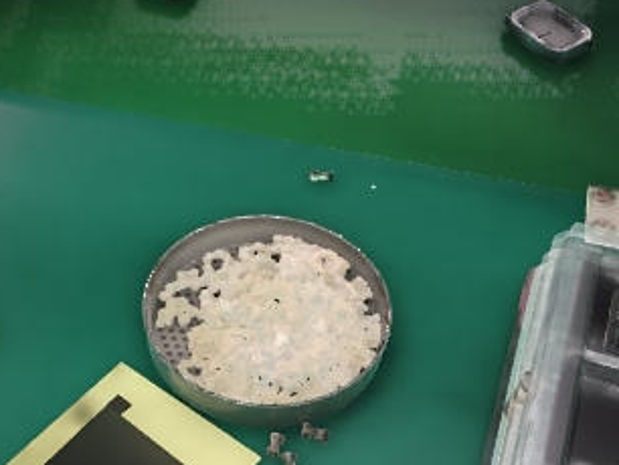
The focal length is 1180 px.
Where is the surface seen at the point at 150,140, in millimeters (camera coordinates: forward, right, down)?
(648, -87, -50)

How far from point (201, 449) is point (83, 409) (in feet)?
0.187

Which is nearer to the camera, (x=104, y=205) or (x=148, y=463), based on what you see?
(x=148, y=463)

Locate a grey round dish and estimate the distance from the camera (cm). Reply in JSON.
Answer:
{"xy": [168, 342], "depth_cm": 55.0}

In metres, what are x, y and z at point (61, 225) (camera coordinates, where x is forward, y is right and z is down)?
(0.600, -0.127, -0.004)

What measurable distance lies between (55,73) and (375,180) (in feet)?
0.651

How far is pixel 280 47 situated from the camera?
715mm

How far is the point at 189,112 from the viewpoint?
26.35 inches

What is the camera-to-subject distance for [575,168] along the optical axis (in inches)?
25.99

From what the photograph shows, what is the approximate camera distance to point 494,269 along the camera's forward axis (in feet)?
1.972

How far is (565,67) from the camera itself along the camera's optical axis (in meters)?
0.721

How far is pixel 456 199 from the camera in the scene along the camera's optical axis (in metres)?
0.634

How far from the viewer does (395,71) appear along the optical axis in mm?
707

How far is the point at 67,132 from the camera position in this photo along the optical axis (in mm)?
648

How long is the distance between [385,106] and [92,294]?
0.703ft

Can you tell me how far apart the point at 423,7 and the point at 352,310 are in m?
0.271
